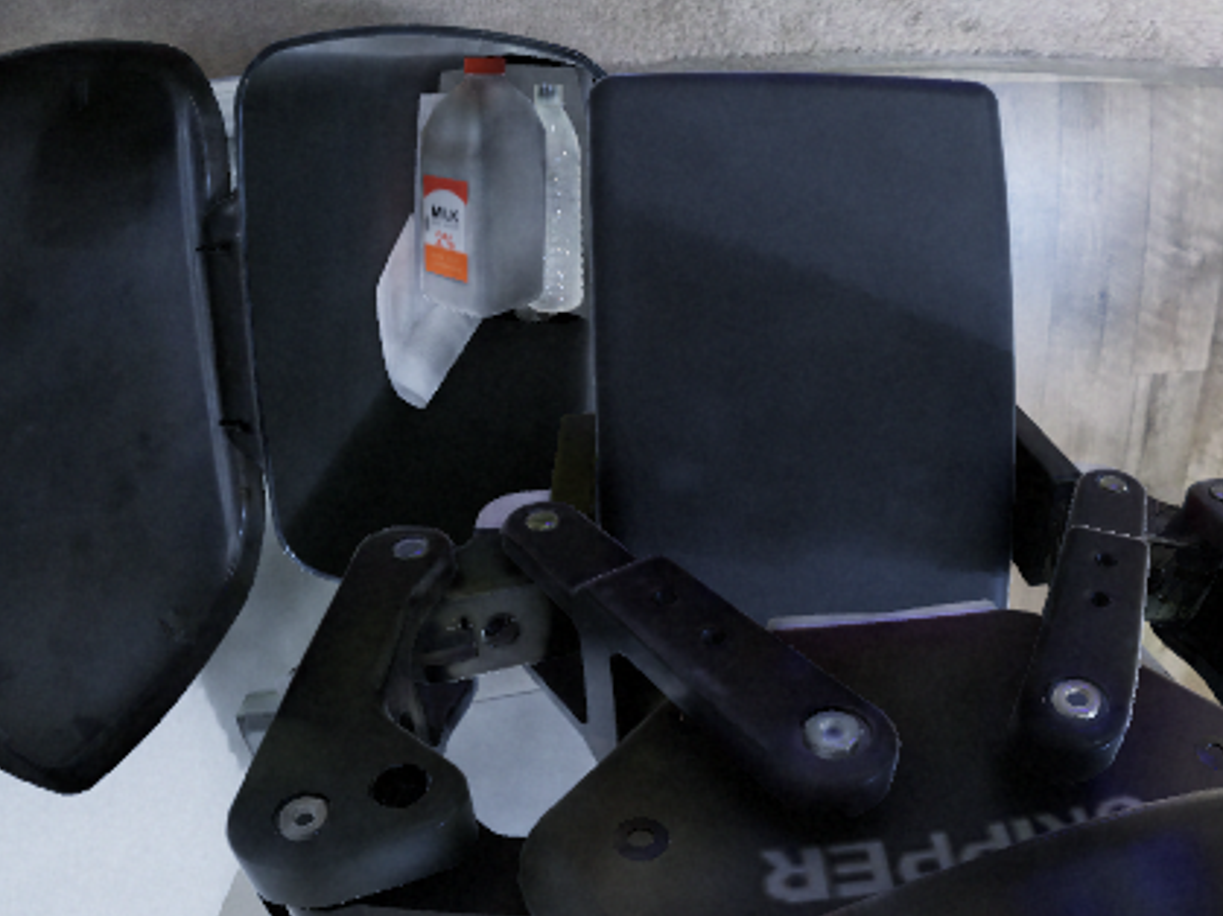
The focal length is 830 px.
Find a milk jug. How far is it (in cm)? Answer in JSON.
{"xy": [468, 275], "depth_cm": 77.1}
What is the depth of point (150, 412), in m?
0.478
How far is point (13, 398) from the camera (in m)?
0.367
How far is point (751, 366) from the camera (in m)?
0.135
